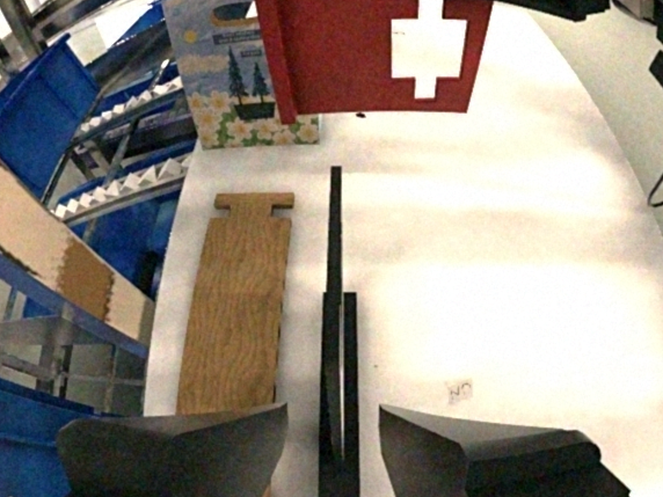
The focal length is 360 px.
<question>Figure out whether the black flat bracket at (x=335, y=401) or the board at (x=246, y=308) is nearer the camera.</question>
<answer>The black flat bracket</answer>
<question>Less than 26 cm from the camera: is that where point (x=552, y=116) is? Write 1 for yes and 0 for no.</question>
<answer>0</answer>
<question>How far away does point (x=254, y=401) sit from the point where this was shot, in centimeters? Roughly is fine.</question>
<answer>Roughly 22 cm</answer>
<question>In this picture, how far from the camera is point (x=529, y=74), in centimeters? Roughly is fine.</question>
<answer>Roughly 41 cm</answer>
